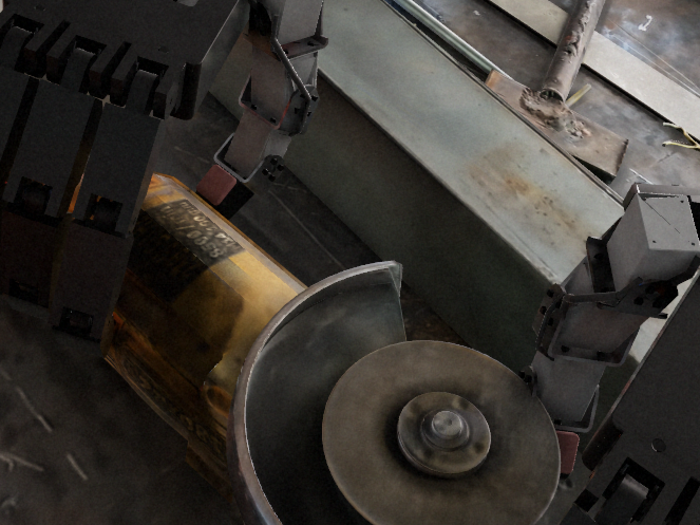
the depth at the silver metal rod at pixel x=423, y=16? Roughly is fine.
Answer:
That's 90 cm.
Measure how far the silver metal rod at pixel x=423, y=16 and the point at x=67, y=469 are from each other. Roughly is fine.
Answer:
My estimate is 51 cm.
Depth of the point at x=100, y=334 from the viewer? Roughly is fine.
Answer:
The depth is 53 cm.
